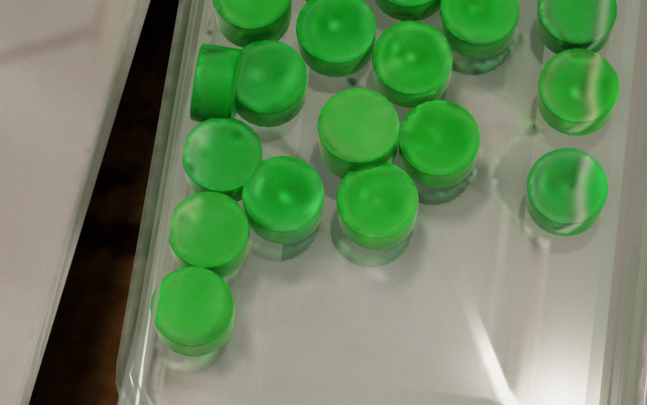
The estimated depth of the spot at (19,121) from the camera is 59.2 centimetres.
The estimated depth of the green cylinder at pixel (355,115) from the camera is 59.9 centimetres.
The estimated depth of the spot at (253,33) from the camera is 61.1 centimetres.
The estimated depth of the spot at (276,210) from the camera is 59.6 centimetres.
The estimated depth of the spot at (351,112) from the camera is 59.9 centimetres.
